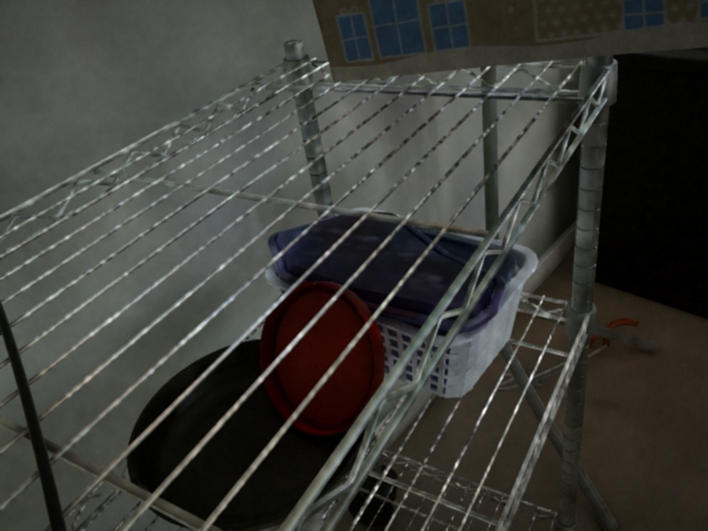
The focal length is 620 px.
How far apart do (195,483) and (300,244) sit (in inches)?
11.49

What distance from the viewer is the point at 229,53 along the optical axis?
0.880 m

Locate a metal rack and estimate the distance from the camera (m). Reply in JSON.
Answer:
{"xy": [600, 510], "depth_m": 1.247}

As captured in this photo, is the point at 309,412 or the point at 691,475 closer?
the point at 309,412

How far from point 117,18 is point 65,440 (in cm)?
55.8

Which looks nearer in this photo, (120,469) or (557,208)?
(120,469)

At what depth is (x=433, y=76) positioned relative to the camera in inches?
49.42

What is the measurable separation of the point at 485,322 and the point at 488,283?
22.5 centimetres

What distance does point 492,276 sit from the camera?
39.7cm

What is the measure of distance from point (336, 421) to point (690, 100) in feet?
4.104

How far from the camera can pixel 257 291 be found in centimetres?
105.1

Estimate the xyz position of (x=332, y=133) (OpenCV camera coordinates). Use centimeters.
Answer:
(-3.8, -23.0, 108.1)

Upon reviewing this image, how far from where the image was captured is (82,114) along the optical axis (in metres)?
0.750

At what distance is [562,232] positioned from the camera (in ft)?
6.570

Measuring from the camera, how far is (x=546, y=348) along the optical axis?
2.403 feet

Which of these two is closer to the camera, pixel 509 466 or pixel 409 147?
pixel 409 147

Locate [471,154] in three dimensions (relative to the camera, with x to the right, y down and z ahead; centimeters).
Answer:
(27.4, -25.9, 144.8)

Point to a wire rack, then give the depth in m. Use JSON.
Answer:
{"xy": [372, 486], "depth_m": 1.236}

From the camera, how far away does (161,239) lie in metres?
0.881
